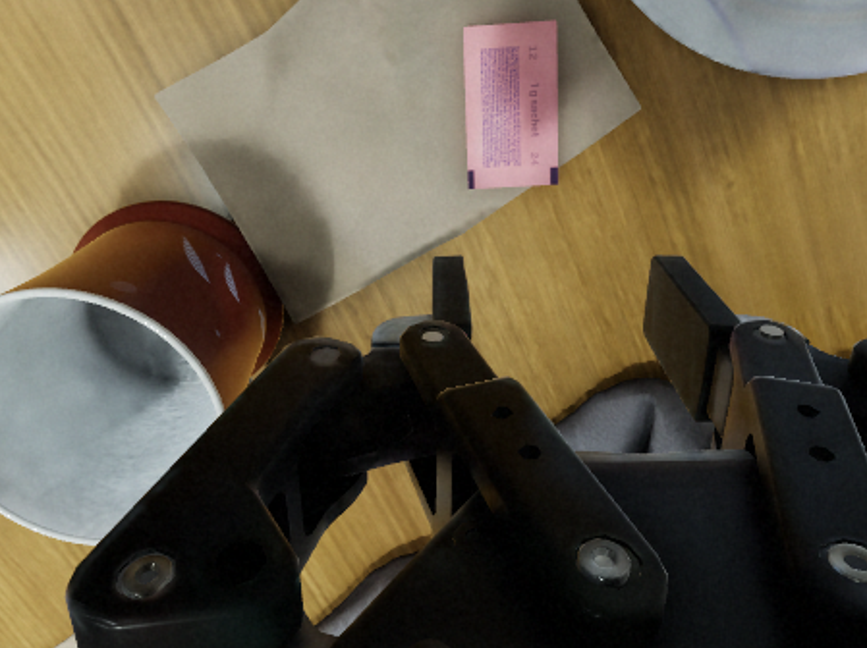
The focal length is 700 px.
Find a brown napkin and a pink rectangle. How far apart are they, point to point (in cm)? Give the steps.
Brown napkin: at (377, 134), depth ~ 27.0 cm
Pink rectangle: at (514, 126), depth ~ 26.3 cm
Difference across the image ~ 5.2 cm
Depth difference = 27.0 - 26.3 = 0.7 cm
Distance = sqrt(difference across the image**2 + depth difference**2) = sqrt(5.2**2 + 0.7**2) = 5.2 cm
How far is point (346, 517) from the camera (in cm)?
34.1
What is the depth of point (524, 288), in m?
0.294
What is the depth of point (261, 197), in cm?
27.7
